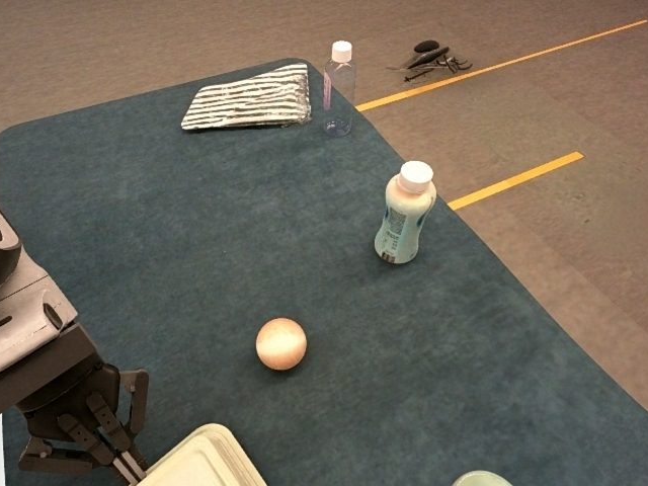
Could you estimate how far the peach coloured sphere at column 273, row 351 is from the camera? Tell me briefly.
I'd say 47.8 cm.
How far is the peach coloured sphere at column 273, row 351 located from the point at column 269, row 358? Tell me briefly.
Somewhere around 1.2 cm.
What is the depth value of the clear plastic water bottle at column 339, row 112? Tell me briefly.
Roughly 76.6 cm.
Would you say the point at column 118, row 374 is behind the point at column 254, row 117, depth-wise, from the camera's view?
Nope
What is the true 3D distance from the clear plastic water bottle at column 339, row 112 to the point at column 254, row 117? Tell me briefly.
I get 18.3 cm.
Please compute the straight-line distance between the point at column 27, row 335 and the point at column 44, row 466. Tell me briefly.
About 15.0 cm apart.
So how far is the point at column 414, row 177 from the point at column 118, row 374? Tell me briefly.
They're about 40.1 cm apart.
Give me the depth of the point at column 44, row 454. Tell me briefly.
About 35.6 cm.
